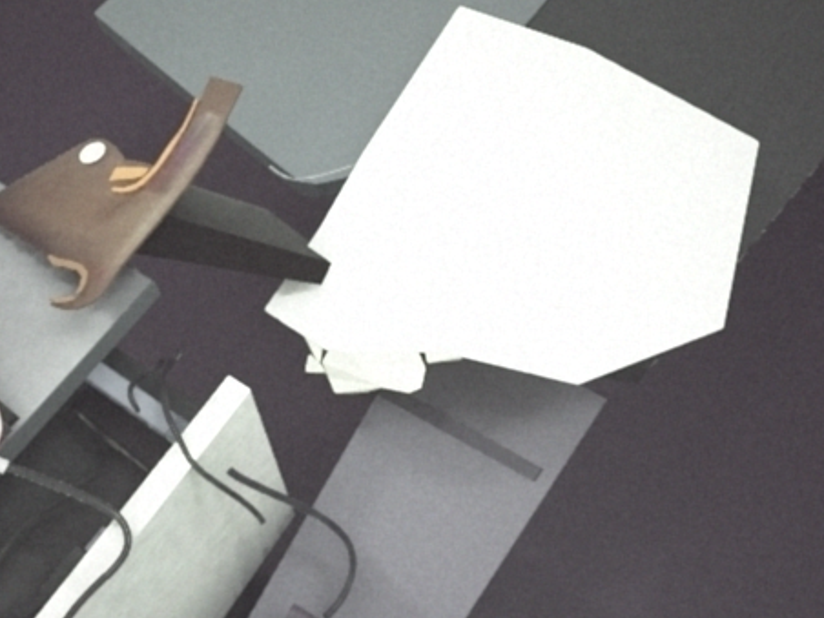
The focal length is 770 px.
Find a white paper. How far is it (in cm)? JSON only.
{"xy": [385, 365], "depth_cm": 54.3}
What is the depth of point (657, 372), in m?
1.22
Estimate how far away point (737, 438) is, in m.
1.16
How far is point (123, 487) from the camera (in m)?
0.51
